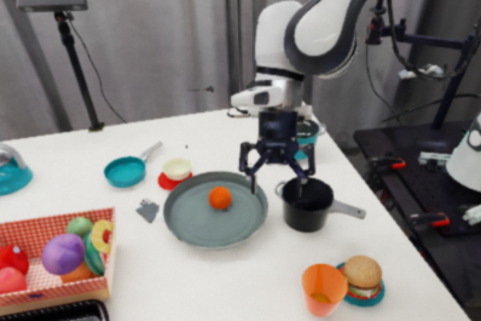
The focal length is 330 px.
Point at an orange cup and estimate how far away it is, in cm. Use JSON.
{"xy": [317, 294], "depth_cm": 65.4}
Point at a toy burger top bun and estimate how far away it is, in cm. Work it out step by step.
Position in the image: (369, 269)
Edges: (344, 271), (381, 271)
Size in pixels = 381 - 344 = 37 px
Real size ≈ 6.7 cm
Depth = focal length × real size / size in pixels = 330 × 6.7 / 37 = 59.8 cm
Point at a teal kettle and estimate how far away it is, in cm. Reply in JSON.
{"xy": [6, 182], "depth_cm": 89.7}
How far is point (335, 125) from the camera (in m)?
2.054
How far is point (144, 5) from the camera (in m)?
1.426
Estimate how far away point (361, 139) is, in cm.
103.8
